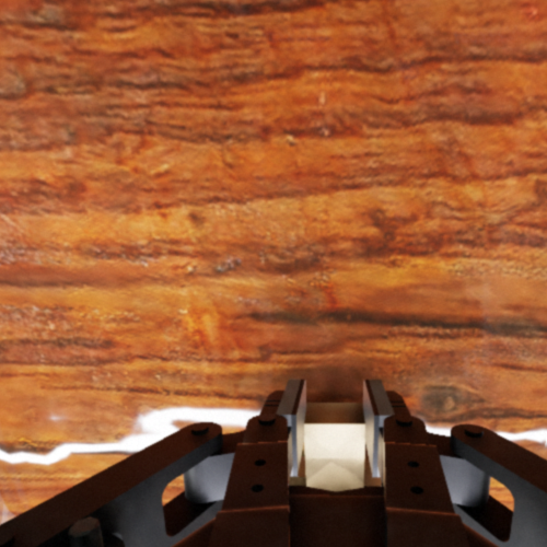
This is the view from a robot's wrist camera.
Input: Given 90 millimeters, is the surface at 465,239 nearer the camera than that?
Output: no
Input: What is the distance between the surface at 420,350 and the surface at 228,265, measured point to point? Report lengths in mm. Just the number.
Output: 108
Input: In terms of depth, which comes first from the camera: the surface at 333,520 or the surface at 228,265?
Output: surface at 333,520
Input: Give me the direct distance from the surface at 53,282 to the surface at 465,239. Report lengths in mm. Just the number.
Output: 204
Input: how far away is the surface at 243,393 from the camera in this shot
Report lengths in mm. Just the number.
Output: 209
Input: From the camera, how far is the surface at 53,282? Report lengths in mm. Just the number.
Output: 210
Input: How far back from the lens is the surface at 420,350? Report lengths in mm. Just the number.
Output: 187
